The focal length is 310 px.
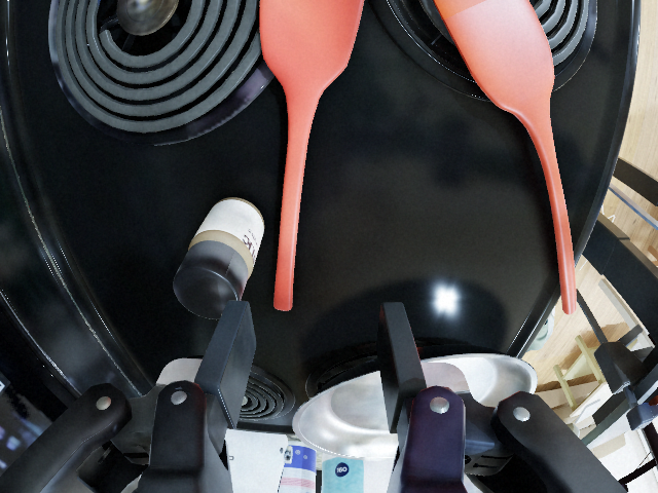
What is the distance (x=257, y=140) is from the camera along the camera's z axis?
19.9 centimetres

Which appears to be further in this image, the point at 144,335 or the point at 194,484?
the point at 144,335

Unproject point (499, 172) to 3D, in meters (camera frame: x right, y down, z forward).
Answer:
(0.129, -0.057, 0.208)

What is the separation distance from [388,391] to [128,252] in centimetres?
27.4

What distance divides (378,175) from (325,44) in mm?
97

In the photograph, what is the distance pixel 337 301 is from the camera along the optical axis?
0.282m

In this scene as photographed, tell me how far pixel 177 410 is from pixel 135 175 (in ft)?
0.719

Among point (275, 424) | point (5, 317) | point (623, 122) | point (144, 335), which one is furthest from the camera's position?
point (275, 424)

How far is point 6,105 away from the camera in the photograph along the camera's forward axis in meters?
0.148

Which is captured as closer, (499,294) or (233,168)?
(233,168)

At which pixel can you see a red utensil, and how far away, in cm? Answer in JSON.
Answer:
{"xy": [498, 33], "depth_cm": 13.5}

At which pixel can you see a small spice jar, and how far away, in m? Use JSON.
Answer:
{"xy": [236, 229], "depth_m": 0.187}

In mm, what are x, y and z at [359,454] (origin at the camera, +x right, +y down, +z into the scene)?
(48, 329, 414)

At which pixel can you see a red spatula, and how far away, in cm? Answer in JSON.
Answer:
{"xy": [328, 36], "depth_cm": 14.9}

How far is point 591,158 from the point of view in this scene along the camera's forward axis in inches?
7.60

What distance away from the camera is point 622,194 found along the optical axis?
0.996 ft

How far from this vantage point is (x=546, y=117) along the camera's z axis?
160 millimetres

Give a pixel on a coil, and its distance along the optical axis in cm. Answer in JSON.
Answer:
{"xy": [148, 14], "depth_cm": 13.6}

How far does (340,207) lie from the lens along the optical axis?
22.9cm

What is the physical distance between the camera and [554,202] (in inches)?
7.75

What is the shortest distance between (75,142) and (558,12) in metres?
0.380
